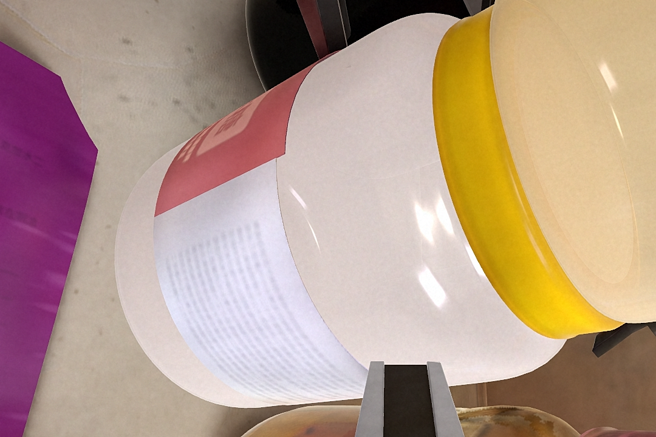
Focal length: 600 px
Q1. Fingertips: closer than 8.5 centimeters to the spot at pixel x=46, y=207?
A1. No.

Q2. Fingertips: closer than 30 centimeters to the spot at pixel x=32, y=277?
A2. Yes.

